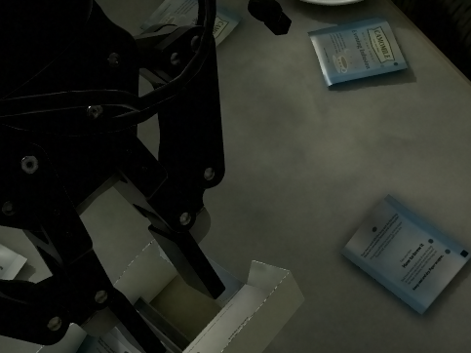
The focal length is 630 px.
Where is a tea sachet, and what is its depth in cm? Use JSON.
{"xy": [357, 58], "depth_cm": 56.3}
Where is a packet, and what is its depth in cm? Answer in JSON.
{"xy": [378, 242], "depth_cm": 47.8}
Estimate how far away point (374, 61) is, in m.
0.56
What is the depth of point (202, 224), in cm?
24.8
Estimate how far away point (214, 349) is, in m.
0.34
